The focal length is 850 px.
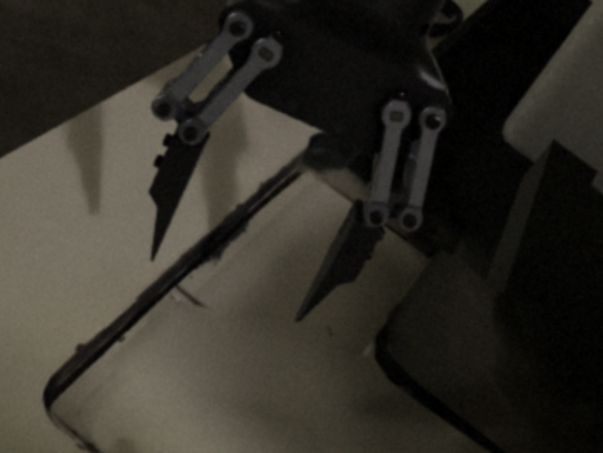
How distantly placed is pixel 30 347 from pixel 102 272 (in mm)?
54

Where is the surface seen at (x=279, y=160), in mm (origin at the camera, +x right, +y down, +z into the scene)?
(-14, -41, 530)

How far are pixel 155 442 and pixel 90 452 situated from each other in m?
0.029

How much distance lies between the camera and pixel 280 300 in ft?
1.566

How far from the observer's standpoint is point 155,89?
0.530 meters

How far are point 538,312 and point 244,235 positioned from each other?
19.5cm

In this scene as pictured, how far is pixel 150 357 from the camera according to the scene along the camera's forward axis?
0.430 m

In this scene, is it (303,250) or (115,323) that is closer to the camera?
(115,323)

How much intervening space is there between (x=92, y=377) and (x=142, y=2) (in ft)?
4.891

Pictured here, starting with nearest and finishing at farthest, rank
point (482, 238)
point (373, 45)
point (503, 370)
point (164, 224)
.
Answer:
1. point (373, 45)
2. point (164, 224)
3. point (503, 370)
4. point (482, 238)

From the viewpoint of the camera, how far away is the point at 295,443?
0.425 metres

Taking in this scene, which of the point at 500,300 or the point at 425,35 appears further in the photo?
the point at 500,300

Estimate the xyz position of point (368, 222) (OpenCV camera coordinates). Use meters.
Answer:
(0.027, -0.002, 0.336)

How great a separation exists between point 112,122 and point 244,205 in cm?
9.0

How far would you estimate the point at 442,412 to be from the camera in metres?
0.473

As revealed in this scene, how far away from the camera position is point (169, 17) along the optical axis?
5.856ft

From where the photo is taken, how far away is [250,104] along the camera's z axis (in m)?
0.553

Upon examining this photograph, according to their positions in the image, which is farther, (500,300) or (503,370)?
(500,300)

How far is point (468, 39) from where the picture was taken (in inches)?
31.66

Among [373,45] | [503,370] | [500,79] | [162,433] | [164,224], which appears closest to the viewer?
[373,45]

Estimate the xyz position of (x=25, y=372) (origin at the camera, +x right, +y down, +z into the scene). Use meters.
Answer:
(-0.121, 0.064, 0.392)

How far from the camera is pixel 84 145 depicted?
0.483 m

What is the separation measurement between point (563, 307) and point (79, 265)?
305 millimetres
